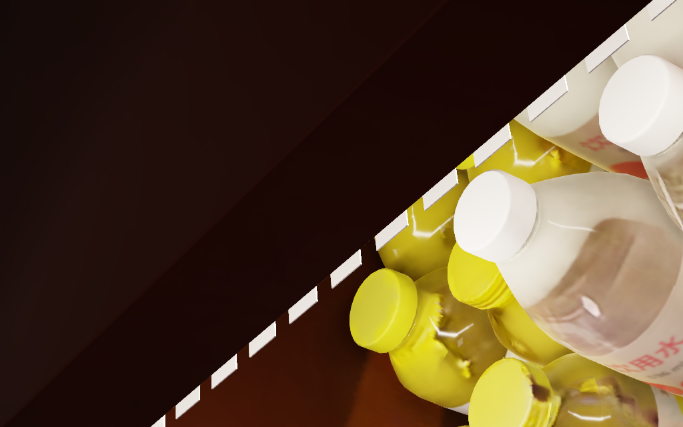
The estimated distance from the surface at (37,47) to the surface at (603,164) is 24.0 cm.
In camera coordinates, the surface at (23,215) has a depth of 48.5 cm.
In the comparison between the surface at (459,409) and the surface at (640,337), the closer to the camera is the surface at (640,337).
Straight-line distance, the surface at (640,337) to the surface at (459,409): 19.3 cm.
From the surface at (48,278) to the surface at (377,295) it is 26.0 cm.
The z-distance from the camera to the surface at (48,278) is 44.8 cm.
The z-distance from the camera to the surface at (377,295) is 68.5 cm.
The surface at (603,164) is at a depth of 62.1 cm.
